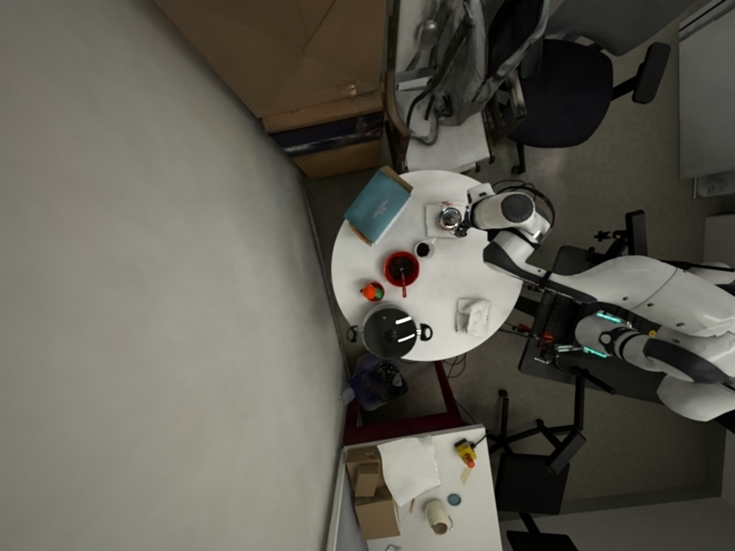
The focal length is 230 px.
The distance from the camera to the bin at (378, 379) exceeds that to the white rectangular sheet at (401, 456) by 72.8 centimeters.
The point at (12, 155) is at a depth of 29.4 centimeters.
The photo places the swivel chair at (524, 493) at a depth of 154.9 centimeters.
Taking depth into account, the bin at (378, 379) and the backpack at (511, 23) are 204.1 centimeters apart.
